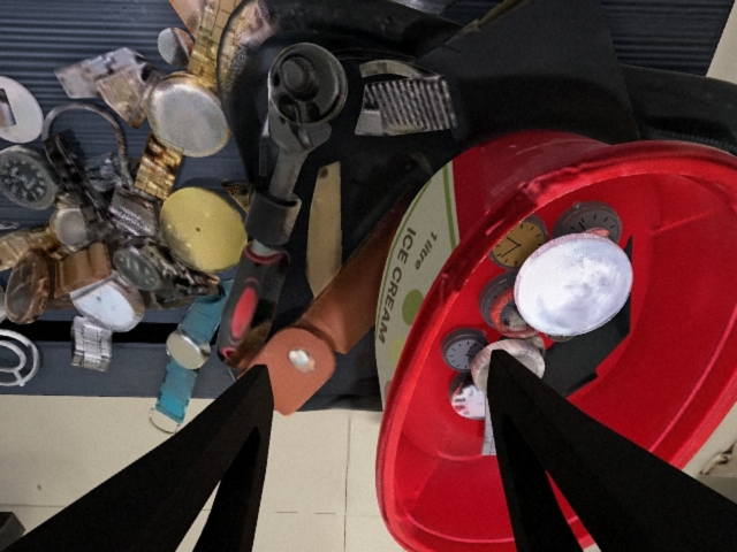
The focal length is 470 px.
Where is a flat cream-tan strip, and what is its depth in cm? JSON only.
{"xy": [327, 201], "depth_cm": 19.7}
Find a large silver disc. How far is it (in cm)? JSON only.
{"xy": [553, 294], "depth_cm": 18.7}
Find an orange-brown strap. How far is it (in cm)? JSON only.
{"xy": [346, 314], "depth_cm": 22.6}
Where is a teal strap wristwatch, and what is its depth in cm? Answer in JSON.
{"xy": [191, 337], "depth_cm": 24.7}
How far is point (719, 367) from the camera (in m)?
0.17
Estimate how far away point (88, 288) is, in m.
0.22
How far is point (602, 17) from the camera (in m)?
0.16
